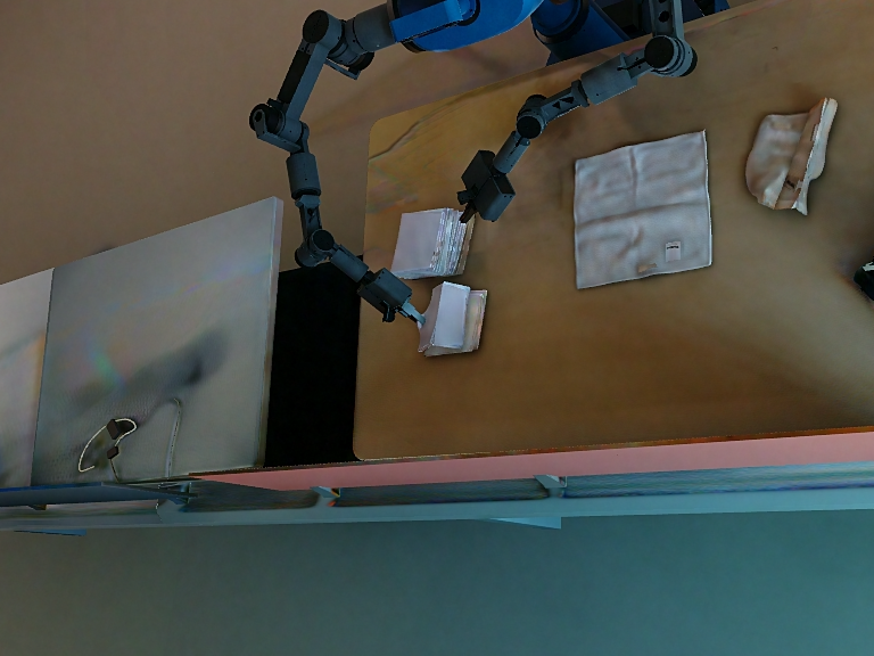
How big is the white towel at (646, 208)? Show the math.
True span ~ 30.4 cm
Opposite edges: (574, 221), (708, 197)
Apparent span = sqrt((708 - 574)**2 + (221 - 197)**2) = 136 px
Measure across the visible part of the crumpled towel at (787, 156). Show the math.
True span ~ 20.8 cm
Opposite edges: (770, 208), (802, 112)
Apparent span = sqrt((802 - 770)**2 + (208 - 112)**2) = 101 px
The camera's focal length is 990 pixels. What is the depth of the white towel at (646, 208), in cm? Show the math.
Distance = focal length * true span / apparent span = 990 * 30.4 / 136 = 221.3 cm
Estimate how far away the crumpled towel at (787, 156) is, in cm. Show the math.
Distance = focal length * true span / apparent span = 990 * 20.8 / 101 = 203.9 cm
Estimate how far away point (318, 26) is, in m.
2.282
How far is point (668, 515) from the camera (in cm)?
270.2
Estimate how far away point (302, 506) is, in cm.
241.5
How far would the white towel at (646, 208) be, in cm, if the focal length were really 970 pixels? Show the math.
Distance = focal length * true span / apparent span = 970 * 30.4 / 136 = 216.8 cm
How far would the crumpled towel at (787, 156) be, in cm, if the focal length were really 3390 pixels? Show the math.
Distance = focal length * true span / apparent span = 3390 * 20.8 / 101 = 698.1 cm
